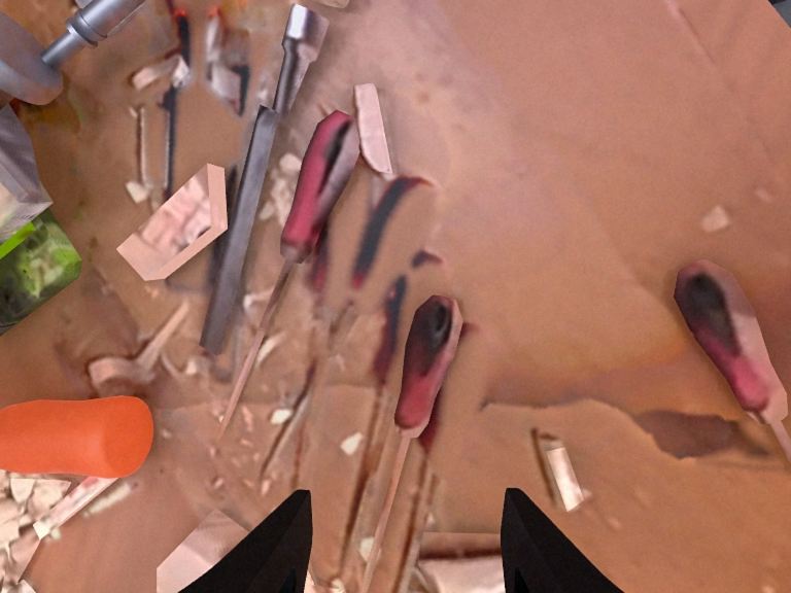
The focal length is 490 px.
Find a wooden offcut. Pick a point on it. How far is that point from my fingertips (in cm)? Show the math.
Where the fingertips would meet: pixel (406, 511), depth ≈ 10.6 cm
Wooden offcut: pixel (153, 256), depth ≈ 20.2 cm
Forward = object depth - fingertip depth = 20.2 - 10.6 = 9.6 cm
Right of the fingertips ≈ -10.1 cm
Down from the fingertips ≈ -6.3 cm
Straight-line distance = sqrt(forward^2 + right^2 + down^2) = sqrt(9.6^2 + (-10.1)^2 + (-6.3)^2) = 15.3 cm
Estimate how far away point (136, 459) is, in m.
0.211
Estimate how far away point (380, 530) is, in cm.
20.9
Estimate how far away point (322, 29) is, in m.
0.182
